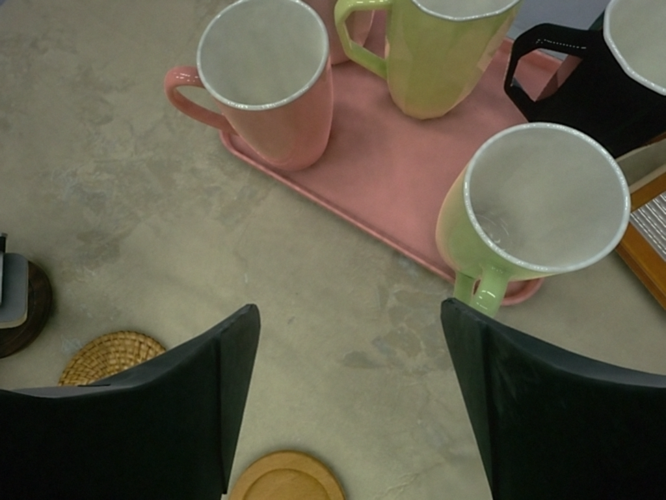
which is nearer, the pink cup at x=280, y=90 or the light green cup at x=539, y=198 the light green cup
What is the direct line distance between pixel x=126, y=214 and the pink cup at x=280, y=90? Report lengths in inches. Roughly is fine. 7 inches
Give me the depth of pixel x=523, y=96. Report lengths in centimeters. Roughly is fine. 23 centimeters
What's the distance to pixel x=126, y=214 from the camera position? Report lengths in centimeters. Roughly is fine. 30 centimeters
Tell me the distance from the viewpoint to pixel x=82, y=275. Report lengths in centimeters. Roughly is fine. 29 centimeters
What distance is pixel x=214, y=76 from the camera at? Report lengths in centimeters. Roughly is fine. 21 centimeters
